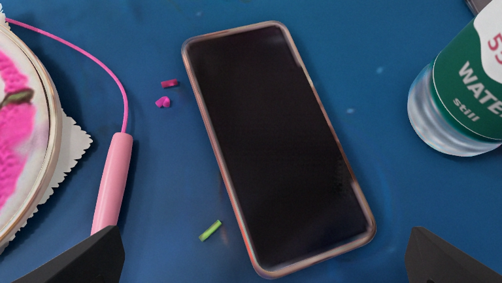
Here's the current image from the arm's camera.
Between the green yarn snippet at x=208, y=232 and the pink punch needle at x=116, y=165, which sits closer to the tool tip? The green yarn snippet is the closer one.
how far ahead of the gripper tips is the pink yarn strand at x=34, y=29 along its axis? The pink yarn strand at x=34, y=29: 6.2 inches.
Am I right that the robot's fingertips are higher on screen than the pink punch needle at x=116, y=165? No.
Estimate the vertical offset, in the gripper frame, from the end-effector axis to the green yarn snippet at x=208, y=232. In gripper coordinates, the vertical correction needed to align with the green yarn snippet at x=208, y=232 is 2.5 inches down.
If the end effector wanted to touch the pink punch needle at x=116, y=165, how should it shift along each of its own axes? Go 3.3 inches left, 1.2 inches down and 3.4 inches forward.
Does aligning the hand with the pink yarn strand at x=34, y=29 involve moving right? No
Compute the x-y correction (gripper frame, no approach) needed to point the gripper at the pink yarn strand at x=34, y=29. To line the gripper up with the pink yarn strand at x=34, y=29 in its own frame, it should move 6.1 inches left and 1.2 inches up.
